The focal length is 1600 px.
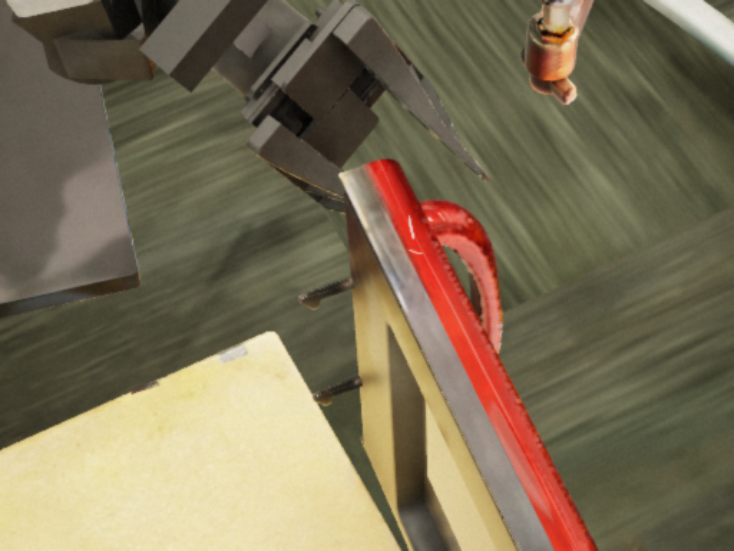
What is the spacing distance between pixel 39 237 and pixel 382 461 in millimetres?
273

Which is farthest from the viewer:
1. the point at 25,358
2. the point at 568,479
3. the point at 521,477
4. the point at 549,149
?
the point at 549,149

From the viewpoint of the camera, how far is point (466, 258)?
0.81 m

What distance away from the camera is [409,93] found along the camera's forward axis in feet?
2.87

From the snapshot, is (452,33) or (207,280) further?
(452,33)

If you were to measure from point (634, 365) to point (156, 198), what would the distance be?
25.28 inches

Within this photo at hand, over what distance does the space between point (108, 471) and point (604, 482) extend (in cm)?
89.9

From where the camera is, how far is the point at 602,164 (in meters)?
2.06

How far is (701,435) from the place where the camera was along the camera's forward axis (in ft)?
6.00

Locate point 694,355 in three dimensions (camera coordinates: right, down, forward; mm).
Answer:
(386, 94, 1888)

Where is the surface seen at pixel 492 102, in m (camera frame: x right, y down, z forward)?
(0.166, -0.229, 2.122)

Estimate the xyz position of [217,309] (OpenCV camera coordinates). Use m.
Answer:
(-0.183, 0.041, 1.958)

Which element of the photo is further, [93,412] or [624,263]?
[624,263]

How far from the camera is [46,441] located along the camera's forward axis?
103.3cm

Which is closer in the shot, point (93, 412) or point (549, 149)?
point (93, 412)

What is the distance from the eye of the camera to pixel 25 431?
187.4 cm

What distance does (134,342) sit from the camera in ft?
6.35

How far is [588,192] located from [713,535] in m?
0.48

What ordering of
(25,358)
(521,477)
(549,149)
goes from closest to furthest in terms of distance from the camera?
1. (521,477)
2. (25,358)
3. (549,149)

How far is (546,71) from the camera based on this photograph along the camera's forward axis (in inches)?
32.46

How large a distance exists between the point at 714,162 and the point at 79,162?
1.17 meters

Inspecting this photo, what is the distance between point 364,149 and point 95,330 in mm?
423

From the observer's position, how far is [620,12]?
2.20 meters
